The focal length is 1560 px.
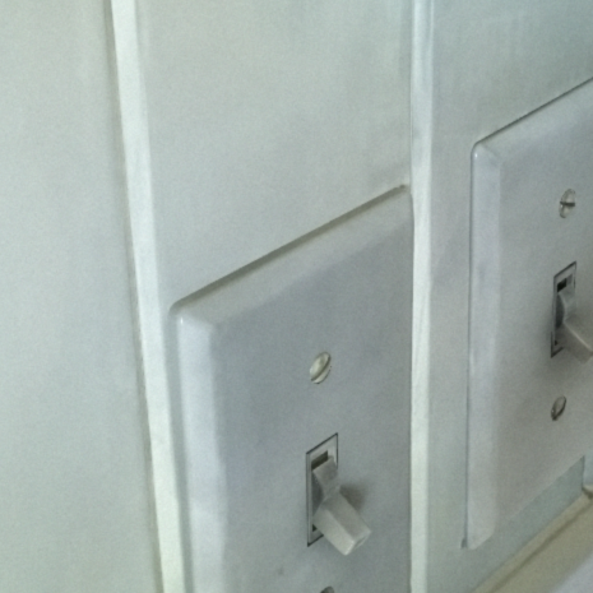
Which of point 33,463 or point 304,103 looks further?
point 304,103

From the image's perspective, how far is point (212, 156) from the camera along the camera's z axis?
0.28m

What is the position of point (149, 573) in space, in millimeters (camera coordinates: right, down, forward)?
(-29, 54, 306)

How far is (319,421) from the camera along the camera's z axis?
32.5cm

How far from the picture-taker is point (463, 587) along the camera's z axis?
41.1 cm

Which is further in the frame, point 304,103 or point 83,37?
point 304,103

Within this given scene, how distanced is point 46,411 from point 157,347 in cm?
2.8

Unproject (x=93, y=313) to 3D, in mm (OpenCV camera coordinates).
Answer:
(-35, 3, 272)

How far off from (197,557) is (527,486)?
0.13m

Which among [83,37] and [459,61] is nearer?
[83,37]

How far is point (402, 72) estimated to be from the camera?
323 millimetres

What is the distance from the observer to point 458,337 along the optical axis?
37.2 cm

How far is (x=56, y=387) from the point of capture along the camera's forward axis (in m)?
0.27

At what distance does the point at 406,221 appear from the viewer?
12.92 inches

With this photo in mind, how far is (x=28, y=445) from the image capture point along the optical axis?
0.27 meters

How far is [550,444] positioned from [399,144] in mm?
121

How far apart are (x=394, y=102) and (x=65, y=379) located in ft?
0.32
